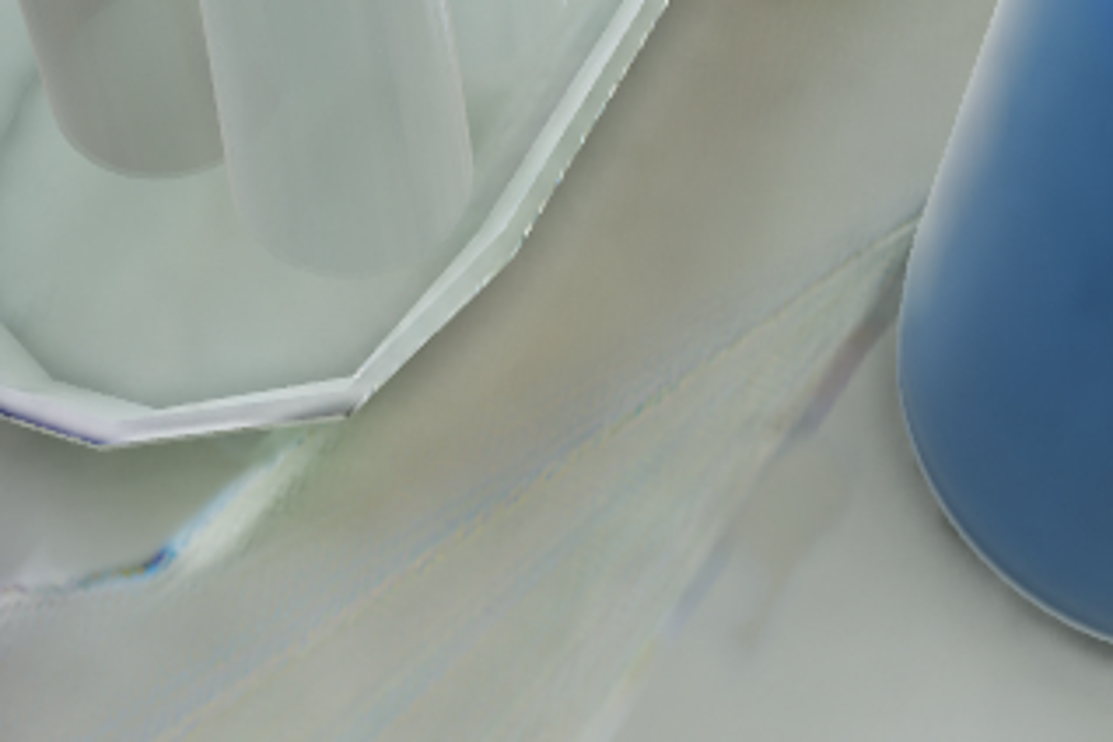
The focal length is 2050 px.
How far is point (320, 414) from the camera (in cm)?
47.9
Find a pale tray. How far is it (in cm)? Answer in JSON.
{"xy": [40, 330], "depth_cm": 52.3}
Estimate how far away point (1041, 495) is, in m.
0.441
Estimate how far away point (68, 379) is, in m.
0.516
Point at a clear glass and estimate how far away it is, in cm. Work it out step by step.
Position in the image: (299, 33)
Opposite edges: (206, 46), (450, 10)
Size in the image = sqrt((450 - 206)^2 + (46 - 10)^2) = 247 px
True size ≈ 5.6 cm
Distance from the camera = focal length * true size / size in the image = 2050 * 5.6 / 247 = 46.5 cm
